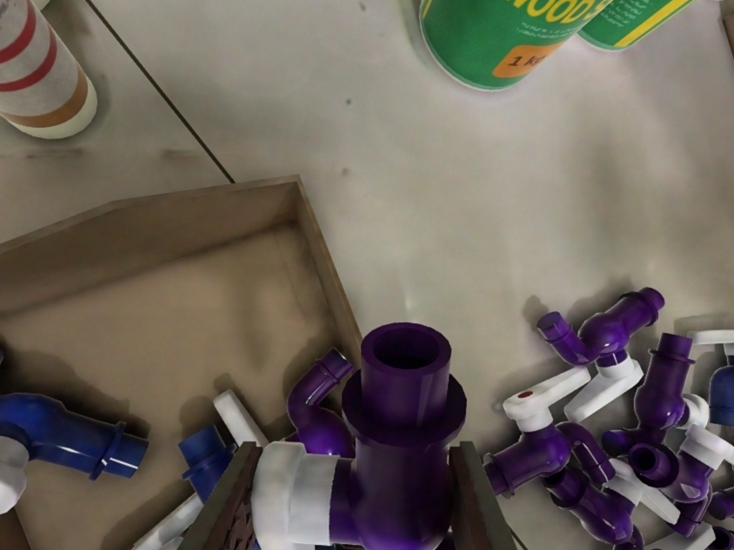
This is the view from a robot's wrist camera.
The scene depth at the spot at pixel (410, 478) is 8.5 cm.
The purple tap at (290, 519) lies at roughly 9.8 cm from the camera.
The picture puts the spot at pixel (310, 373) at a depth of 21.6 cm.
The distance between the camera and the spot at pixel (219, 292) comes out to 23.0 cm.
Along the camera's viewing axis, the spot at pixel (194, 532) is 8.1 cm out.
